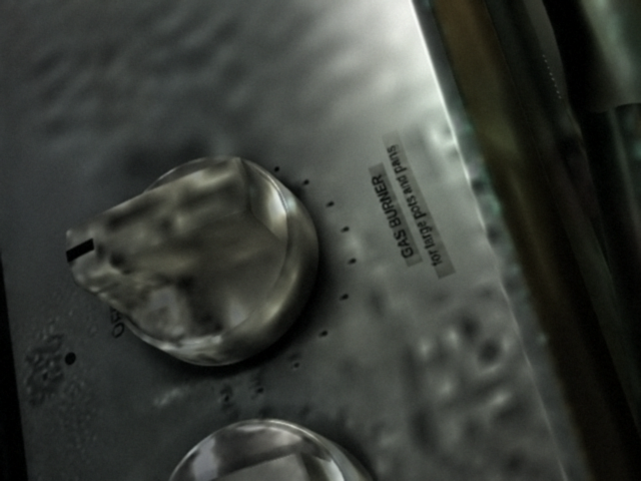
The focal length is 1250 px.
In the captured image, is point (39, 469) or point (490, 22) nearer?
point (39, 469)

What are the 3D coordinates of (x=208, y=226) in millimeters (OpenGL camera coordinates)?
(-24, 3, -275)

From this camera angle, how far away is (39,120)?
360mm

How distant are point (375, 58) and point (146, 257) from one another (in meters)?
0.08

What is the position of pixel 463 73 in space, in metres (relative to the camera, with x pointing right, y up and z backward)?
(0.036, 0.042, -0.318)

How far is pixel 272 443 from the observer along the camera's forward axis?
27.2cm

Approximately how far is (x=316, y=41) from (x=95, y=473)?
0.409ft

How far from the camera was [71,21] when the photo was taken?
36.9cm

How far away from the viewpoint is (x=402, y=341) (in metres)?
0.29

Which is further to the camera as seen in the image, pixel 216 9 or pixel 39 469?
pixel 216 9

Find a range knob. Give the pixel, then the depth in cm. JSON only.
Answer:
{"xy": [194, 258], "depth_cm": 28.6}

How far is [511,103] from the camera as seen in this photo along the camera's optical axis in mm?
338

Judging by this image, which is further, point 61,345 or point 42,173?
point 42,173

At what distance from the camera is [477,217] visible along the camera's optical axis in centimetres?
29.4

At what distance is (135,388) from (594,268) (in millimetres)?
232

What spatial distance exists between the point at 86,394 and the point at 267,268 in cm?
6.6

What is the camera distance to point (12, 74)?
1.216 feet

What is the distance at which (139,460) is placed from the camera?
308mm
